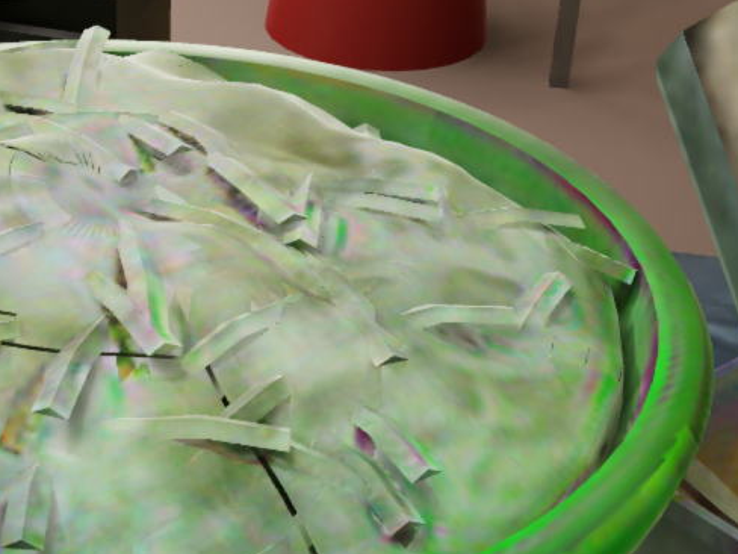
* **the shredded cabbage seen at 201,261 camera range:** 291 millimetres
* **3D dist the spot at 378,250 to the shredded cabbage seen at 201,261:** 37 millimetres
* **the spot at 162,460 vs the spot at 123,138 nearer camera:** The spot at 162,460
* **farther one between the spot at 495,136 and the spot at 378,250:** The spot at 495,136
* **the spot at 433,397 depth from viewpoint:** 279 millimetres
